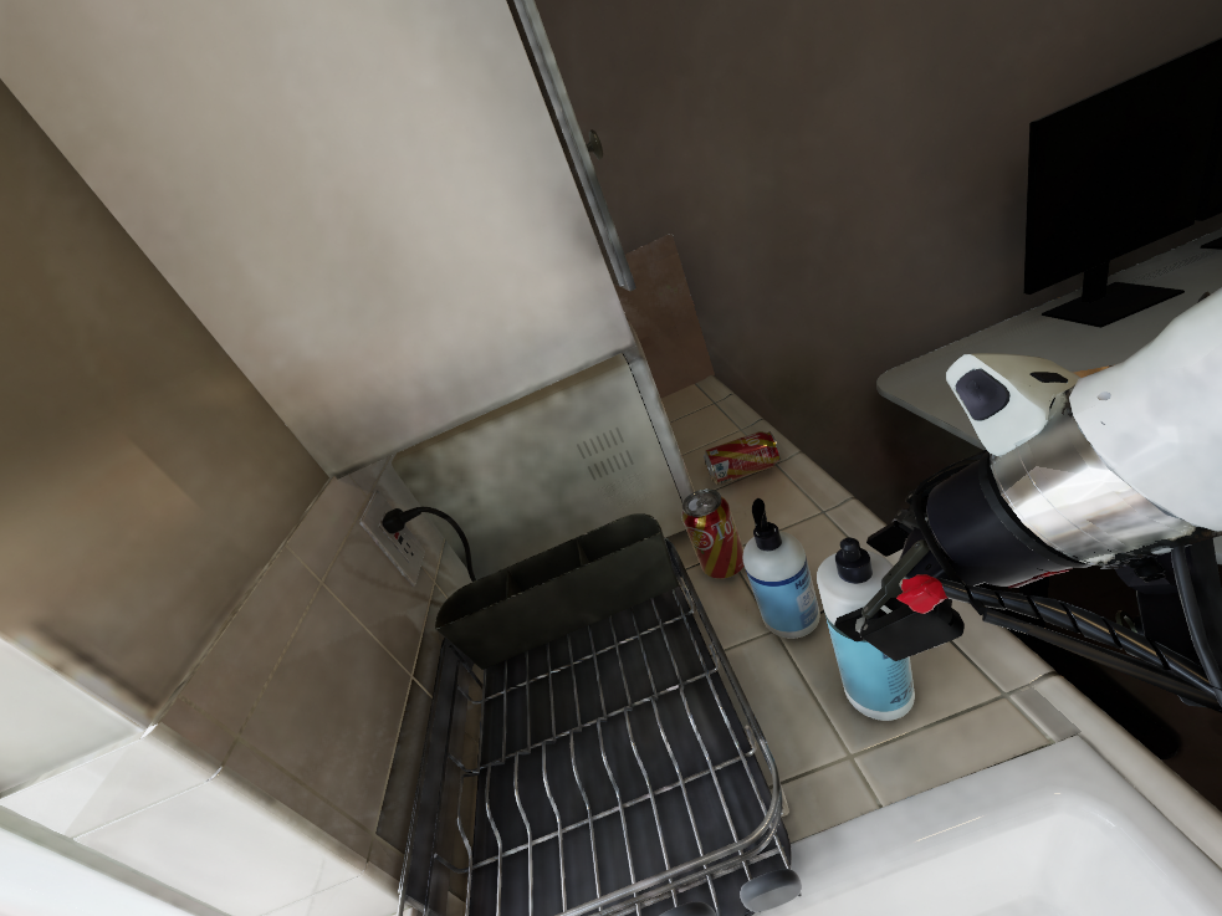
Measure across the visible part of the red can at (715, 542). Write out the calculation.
True span ≈ 12.7 cm
Edge pixels: (698, 491), (727, 577)
Span in the image = √((727 − 698)² + (577 − 491)²) = 91 px
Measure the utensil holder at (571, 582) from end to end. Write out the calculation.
True span ≈ 29.3 cm
Edge pixels: (447, 638), (666, 545)
Span in the image = √((666 − 447)² + (638 − 545)²) = 238 px
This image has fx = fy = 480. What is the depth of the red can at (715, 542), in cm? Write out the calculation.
Distance = focal length × true span / span in the image = 480 × 12.7 / 91 = 67.0 cm
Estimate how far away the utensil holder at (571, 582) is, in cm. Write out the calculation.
Distance = focal length × true span / span in the image = 480 × 29.3 / 238 = 59.1 cm
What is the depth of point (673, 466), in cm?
71.6
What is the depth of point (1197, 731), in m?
1.040
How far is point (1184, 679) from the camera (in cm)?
21.5
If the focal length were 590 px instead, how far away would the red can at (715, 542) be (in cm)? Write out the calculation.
Distance = focal length × true span / span in the image = 590 × 12.7 / 91 = 82.3 cm
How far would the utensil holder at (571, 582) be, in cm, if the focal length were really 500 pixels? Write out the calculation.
Distance = focal length × true span / span in the image = 500 × 29.3 / 238 = 61.6 cm
